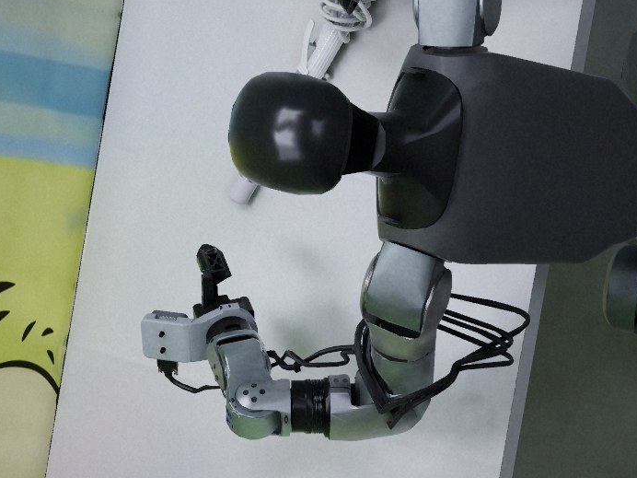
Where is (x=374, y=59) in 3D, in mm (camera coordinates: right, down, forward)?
(62, -201, 3216)

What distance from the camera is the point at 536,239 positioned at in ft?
9.26

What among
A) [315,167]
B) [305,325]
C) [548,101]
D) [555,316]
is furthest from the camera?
[555,316]

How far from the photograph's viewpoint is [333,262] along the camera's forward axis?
3.23m

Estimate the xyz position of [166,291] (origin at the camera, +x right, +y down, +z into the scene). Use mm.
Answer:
(-177, 61, 3349)

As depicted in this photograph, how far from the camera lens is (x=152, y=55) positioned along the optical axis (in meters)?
3.38

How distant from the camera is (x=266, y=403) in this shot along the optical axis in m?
2.94

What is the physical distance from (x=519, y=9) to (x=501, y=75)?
0.38 meters

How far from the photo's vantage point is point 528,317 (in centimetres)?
291.6

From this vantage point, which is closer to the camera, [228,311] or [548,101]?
[548,101]

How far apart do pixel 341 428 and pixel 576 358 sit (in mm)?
987

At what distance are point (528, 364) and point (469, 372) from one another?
0.07m

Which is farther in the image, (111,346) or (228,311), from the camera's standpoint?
(111,346)

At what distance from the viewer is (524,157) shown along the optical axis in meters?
2.79

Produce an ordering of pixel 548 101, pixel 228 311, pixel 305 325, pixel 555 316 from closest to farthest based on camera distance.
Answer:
pixel 548 101
pixel 228 311
pixel 305 325
pixel 555 316

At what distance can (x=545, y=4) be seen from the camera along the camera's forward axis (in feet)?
10.18

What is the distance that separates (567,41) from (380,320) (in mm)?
421

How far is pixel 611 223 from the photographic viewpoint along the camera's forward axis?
289.3 cm

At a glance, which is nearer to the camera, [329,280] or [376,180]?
[376,180]

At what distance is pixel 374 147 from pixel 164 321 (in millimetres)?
418

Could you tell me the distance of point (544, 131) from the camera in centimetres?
279.8

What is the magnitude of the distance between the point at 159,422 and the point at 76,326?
16.7cm

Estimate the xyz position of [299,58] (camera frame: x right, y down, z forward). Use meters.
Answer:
(-0.021, -0.205, 3.270)
